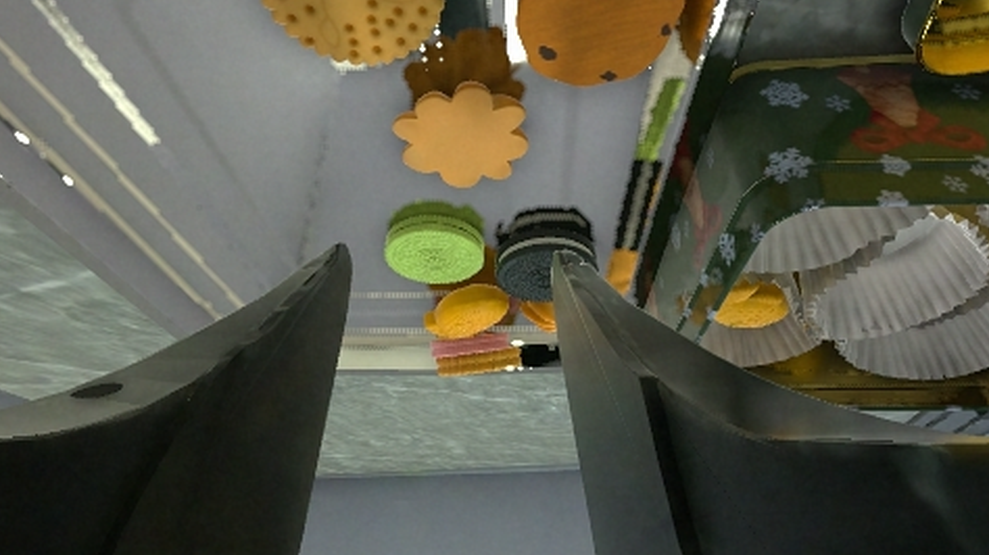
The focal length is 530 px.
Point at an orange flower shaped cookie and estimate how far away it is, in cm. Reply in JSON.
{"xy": [489, 126], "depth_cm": 16.3}
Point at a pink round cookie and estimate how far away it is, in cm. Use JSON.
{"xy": [489, 345], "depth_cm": 27.9}
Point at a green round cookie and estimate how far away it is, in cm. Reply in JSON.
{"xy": [453, 255], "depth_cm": 23.2}
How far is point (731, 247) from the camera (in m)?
0.16
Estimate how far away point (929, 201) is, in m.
0.13
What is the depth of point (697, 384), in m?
0.07
